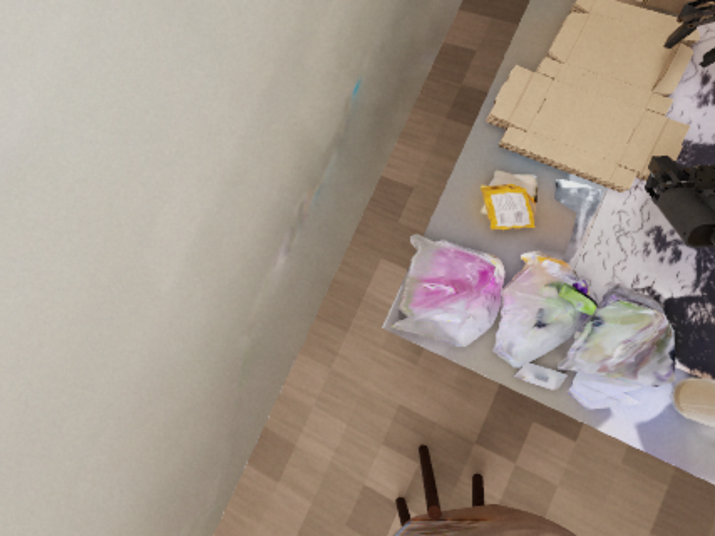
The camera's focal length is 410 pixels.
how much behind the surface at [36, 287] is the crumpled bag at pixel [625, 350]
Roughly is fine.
roughly 13 inches

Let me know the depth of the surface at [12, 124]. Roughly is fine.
roughly 14 inches

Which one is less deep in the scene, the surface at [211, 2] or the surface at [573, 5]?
the surface at [211, 2]

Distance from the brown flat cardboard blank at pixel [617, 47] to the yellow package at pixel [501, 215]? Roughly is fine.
roughly 17 inches

